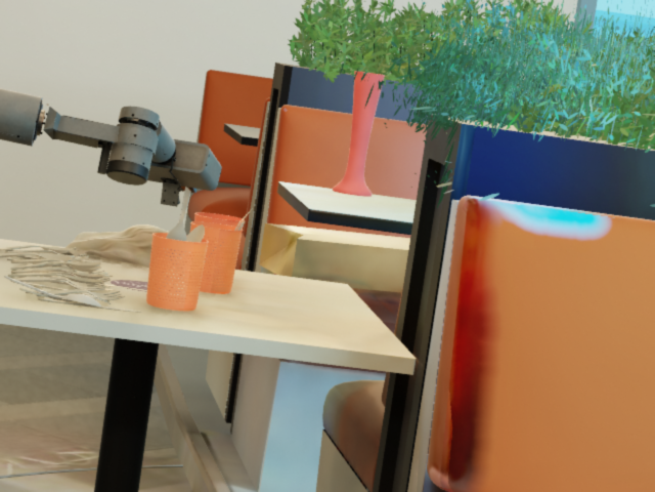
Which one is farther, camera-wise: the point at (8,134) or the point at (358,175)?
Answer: point at (358,175)
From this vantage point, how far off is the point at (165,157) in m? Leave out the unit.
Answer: 3.00
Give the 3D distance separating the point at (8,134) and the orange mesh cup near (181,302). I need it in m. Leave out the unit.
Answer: 0.44
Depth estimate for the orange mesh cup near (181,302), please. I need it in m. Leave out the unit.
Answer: 3.15
